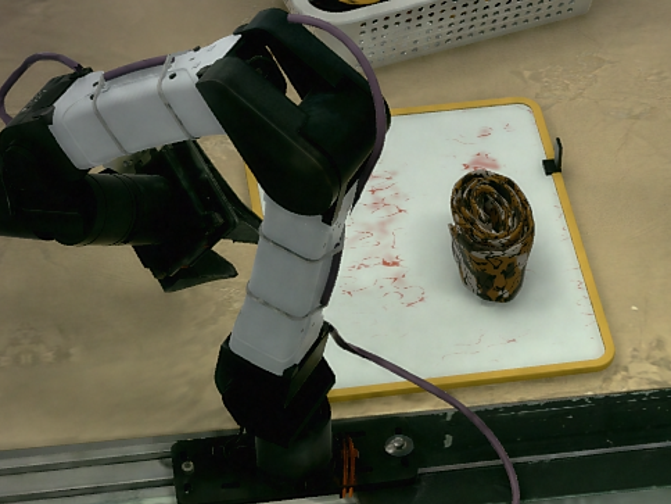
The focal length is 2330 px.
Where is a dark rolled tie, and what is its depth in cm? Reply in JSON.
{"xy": [515, 225], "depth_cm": 204.5}
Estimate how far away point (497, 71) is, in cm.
230.5
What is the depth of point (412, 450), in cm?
193.7
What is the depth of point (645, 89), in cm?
229.1
